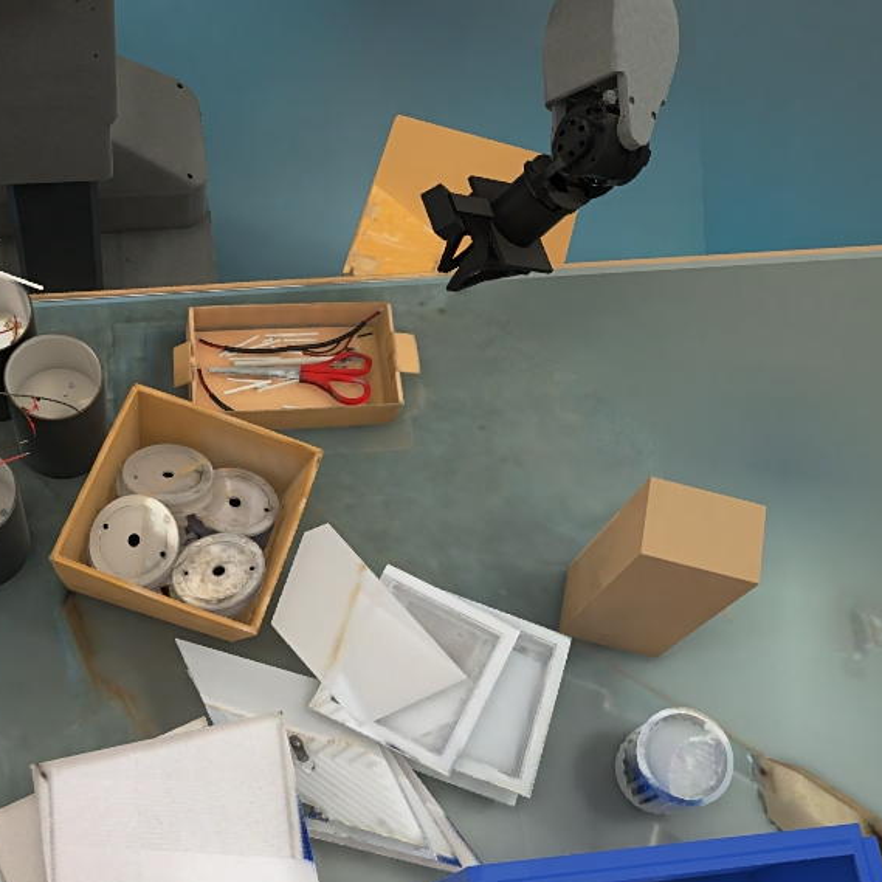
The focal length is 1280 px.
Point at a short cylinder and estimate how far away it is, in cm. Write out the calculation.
Location: (668, 752)
Opposite edges: (615, 774), (729, 746)
Span in pixels = √((729 − 615)² + (774 − 746)²) = 117 px
Real span ≈ 11.8 cm
Distance = focal length × real span ÷ span in pixels = 1280 × 11.8 ÷ 117 = 129.1 cm
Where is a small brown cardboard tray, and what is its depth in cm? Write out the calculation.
Location: (326, 411)
Opposite edges: (173, 369), (418, 362)
Span in pixels = √((418 − 173)² + (369 − 362)²) = 245 px
Real span ≈ 26.5 cm
Distance = focal length × real span ÷ span in pixels = 1280 × 26.5 ÷ 245 = 138.4 cm
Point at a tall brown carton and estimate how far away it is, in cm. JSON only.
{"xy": [682, 544], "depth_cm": 113.0}
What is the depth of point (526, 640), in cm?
128.3
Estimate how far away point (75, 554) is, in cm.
124.8
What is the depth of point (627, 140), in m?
1.11
